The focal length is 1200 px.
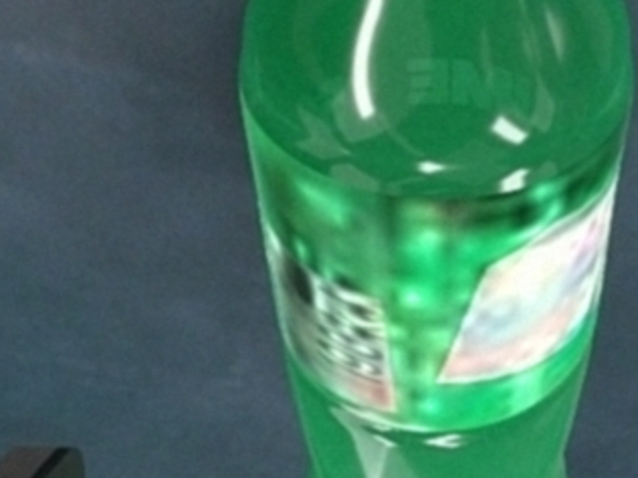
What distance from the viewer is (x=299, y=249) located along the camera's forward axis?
19.6 centimetres

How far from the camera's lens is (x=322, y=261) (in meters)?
0.194

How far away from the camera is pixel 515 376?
20.9 cm

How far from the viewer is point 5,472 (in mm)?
138

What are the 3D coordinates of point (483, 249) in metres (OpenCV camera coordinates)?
(0.025, 0.001, 0.181)

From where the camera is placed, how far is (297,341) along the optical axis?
8.69 inches

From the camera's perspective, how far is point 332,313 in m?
0.202

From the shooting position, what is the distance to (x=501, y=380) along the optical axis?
0.684ft

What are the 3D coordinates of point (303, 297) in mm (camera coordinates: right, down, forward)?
(-2, 10, 206)

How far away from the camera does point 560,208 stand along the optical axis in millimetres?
181
